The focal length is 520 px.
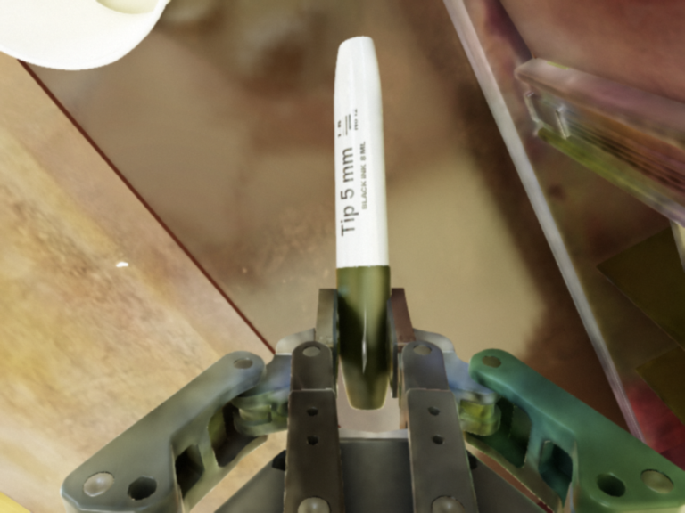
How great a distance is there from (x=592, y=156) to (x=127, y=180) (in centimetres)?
27.4

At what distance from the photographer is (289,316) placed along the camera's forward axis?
39.1 centimetres

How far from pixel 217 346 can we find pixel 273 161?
6.14 inches

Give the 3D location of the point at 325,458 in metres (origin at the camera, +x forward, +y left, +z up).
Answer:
(0.110, 0.003, -0.042)

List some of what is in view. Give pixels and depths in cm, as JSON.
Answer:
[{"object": "marker", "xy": [353, 240], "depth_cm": 18.6}]

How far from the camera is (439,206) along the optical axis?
1.185 ft

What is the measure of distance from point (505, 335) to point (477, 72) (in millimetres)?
209

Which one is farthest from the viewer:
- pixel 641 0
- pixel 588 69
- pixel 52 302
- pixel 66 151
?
pixel 52 302

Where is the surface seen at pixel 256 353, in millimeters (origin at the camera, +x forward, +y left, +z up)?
(406, 67, -75)

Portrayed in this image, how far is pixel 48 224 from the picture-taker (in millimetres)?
347

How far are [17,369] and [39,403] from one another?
0.128 feet

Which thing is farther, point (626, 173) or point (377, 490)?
point (626, 173)

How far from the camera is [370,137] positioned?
7.38 inches

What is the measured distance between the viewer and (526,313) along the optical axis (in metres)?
0.413

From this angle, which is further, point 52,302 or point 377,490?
point 52,302

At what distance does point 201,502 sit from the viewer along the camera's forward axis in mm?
511

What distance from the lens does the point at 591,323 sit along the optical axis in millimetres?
420

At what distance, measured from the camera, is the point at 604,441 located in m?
0.119
